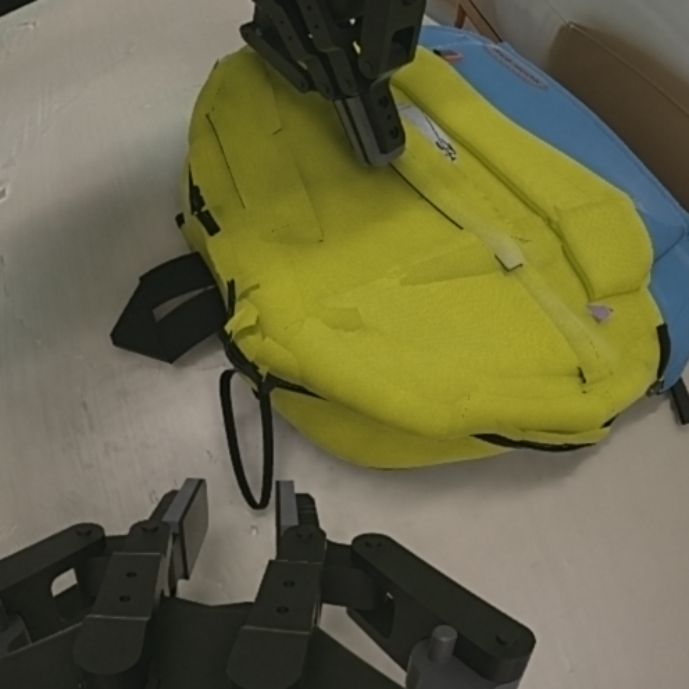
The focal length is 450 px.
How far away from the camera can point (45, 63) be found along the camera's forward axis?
0.340 m

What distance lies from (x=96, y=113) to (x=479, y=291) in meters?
0.341

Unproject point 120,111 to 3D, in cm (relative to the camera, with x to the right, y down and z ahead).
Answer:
(-18.2, -19.5, 30.1)

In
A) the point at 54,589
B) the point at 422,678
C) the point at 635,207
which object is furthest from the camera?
the point at 635,207

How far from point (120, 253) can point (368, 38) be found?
0.190 metres

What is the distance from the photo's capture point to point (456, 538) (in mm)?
198

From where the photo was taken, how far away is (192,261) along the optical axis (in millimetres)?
231

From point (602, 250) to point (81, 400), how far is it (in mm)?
277

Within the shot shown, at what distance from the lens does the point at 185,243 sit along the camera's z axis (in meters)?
0.251

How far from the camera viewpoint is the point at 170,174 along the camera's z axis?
0.897 feet

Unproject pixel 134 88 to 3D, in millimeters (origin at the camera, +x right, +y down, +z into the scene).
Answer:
(-180, -229, 316)

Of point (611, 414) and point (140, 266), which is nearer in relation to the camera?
point (611, 414)

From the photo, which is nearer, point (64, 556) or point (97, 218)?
point (64, 556)

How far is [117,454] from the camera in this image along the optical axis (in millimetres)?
197

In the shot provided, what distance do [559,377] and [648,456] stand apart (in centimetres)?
13.0

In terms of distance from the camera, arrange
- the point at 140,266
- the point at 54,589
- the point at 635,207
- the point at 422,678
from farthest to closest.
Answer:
the point at 140,266
the point at 635,207
the point at 54,589
the point at 422,678

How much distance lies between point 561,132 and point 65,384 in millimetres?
333

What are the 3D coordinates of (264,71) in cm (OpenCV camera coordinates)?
(-4.2, -15.9, 22.2)

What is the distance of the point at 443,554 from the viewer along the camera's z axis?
19.4 cm

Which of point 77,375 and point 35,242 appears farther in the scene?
point 35,242

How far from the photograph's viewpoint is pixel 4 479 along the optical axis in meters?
0.182

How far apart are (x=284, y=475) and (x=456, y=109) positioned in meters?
0.228

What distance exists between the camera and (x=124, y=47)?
0.349 m
